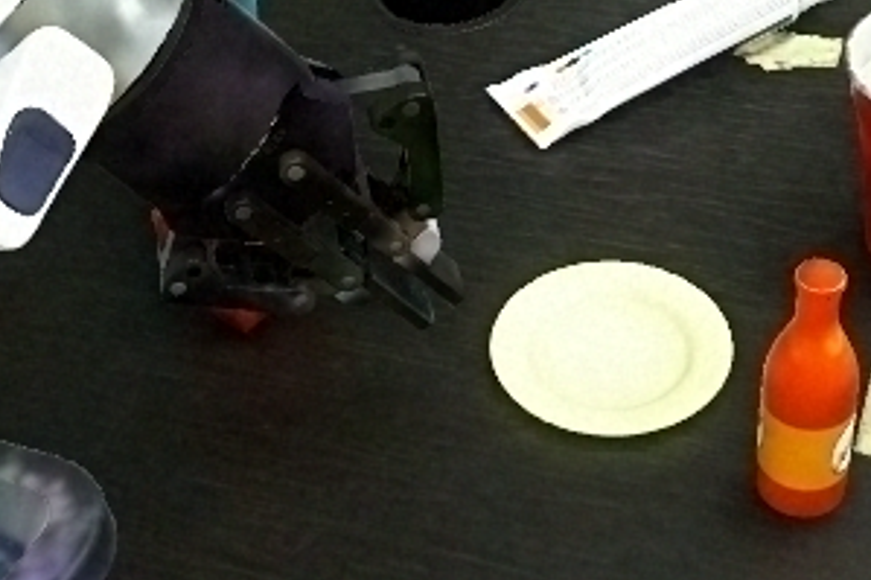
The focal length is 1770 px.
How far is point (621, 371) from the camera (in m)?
0.715
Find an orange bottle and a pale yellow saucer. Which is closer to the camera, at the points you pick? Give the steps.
Orange bottle: at (825, 377), depth ≈ 60.6 cm
Pale yellow saucer: at (572, 322), depth ≈ 73.9 cm
Comparison: 60.6 < 73.9
Closer: orange bottle
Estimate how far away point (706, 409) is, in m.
0.698
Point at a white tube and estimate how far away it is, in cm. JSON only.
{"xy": [758, 13], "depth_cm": 84.8}
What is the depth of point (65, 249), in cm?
81.4
